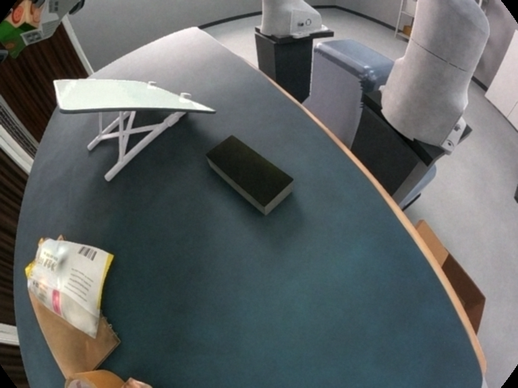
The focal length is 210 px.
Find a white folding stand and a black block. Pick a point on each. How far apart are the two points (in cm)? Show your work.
White folding stand: pixel (160, 129), depth ≈ 33.7 cm
Black block: pixel (253, 184), depth ≈ 24.1 cm
Gap in the image plane ≈ 19.6 cm
Depth gap = 33.7 - 24.1 = 9.6 cm
Straight-line distance = √(gap in the image plane² + depth gap²) = √(19.6² + 9.6²) = 21.8 cm
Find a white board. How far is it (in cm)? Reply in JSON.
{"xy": [91, 99], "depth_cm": 18.2}
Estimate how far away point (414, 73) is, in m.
0.211
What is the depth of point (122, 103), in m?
0.198
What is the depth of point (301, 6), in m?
0.441
